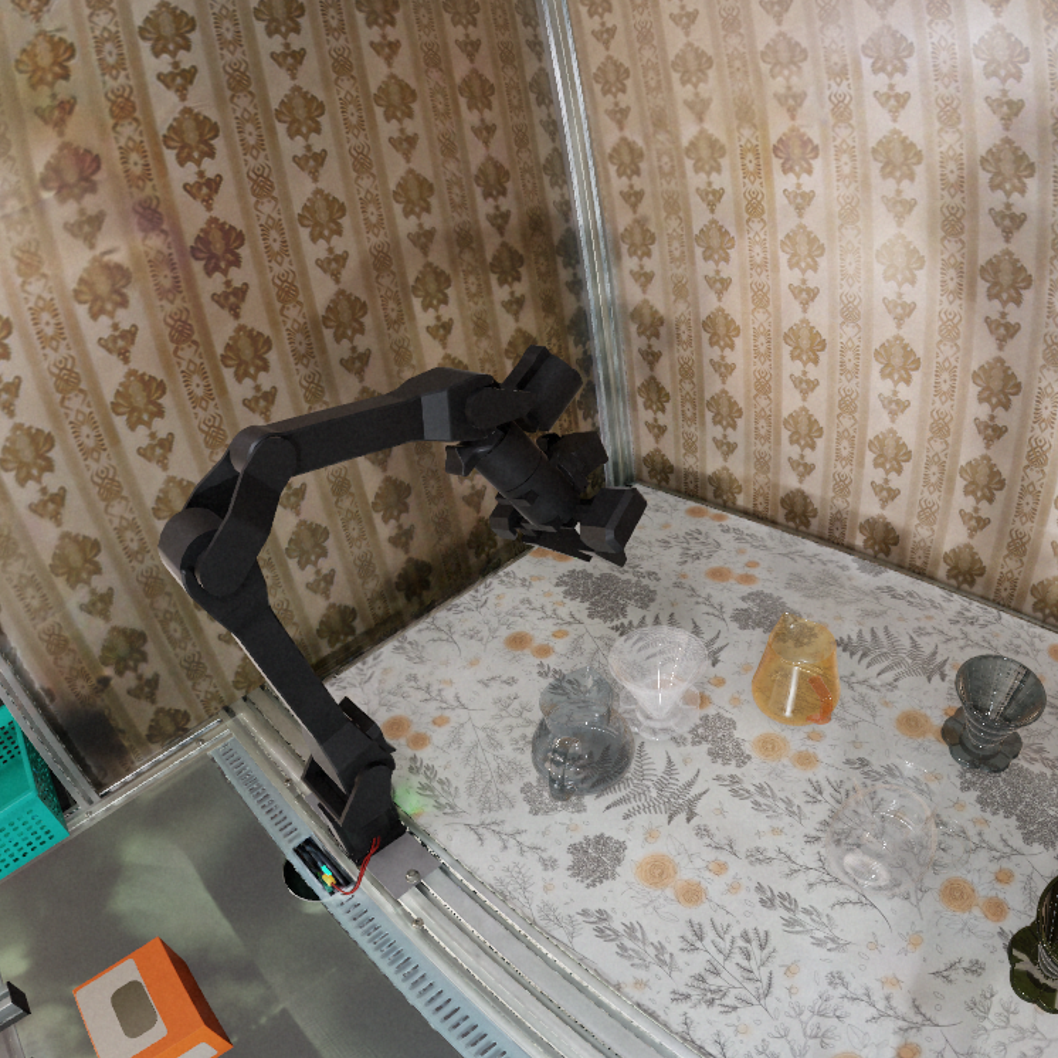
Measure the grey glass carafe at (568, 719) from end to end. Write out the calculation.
Actual size ≈ 12.3 cm
Endpoints: (551, 681), (602, 791)
Size in pixels = sqrt((602 - 551)^2 + (791 - 681)^2) = 121 px
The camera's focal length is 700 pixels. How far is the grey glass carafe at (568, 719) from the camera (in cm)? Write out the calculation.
Distance = focal length * actual size / size in pixels = 700 * 12.3 / 121 = 71.2 cm
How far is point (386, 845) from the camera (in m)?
0.674
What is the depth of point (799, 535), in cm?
105.1
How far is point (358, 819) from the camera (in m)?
0.622
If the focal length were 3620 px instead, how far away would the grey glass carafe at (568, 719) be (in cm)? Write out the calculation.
Distance = focal length * actual size / size in pixels = 3620 * 12.3 / 121 = 368.0 cm
